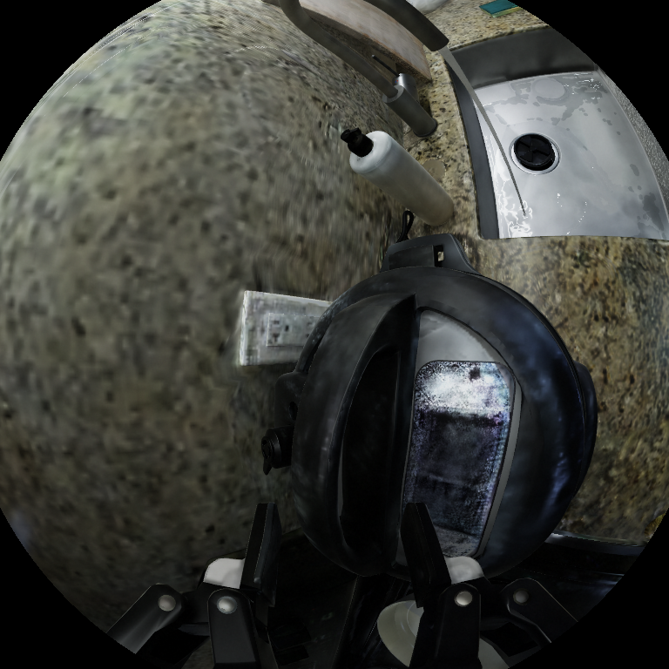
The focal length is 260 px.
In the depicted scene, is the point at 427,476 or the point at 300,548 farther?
the point at 300,548

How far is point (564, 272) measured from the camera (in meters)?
0.221

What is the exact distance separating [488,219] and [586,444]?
14.83 inches

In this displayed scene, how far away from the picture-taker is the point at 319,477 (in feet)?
0.312

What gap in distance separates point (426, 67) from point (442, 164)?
0.291 metres

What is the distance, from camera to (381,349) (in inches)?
4.79

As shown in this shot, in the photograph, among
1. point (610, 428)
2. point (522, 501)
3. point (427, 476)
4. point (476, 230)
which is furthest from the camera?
point (476, 230)

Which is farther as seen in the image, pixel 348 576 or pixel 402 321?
pixel 348 576

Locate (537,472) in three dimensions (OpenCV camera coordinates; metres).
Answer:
(0.086, 0.058, 0.075)

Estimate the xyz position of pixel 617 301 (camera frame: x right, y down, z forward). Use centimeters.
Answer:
(32.7, -3.8, 16.9)

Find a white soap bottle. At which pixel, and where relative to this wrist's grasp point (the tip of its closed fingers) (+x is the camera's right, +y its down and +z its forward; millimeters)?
[412, 191], offset (92, -246, 187)

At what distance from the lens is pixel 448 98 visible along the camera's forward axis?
1.031ft

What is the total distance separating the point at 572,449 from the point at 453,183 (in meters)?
0.398

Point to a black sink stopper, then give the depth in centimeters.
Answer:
(523, 150), 33.8 centimeters

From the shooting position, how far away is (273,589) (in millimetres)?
55

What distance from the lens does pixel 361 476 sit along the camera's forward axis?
0.130 m

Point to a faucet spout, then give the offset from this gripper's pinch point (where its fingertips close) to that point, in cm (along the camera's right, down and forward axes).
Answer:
(392,91), offset (8.9, -45.7, 19.1)

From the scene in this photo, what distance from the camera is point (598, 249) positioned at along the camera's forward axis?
184mm

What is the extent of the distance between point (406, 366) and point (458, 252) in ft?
0.293

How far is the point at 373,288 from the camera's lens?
0.154 metres
